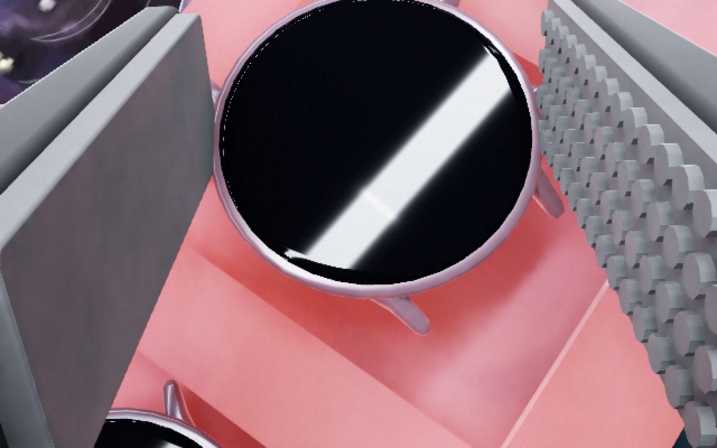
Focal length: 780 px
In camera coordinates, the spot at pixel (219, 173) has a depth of 10 centimetres.
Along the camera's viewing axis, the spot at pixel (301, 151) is 10 centimetres out.
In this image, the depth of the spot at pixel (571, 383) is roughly 10 centimetres.
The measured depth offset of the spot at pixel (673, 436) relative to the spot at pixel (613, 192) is 3 centimetres.
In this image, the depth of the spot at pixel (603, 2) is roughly 9 centimetres.
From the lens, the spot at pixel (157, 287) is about 8 centimetres away.
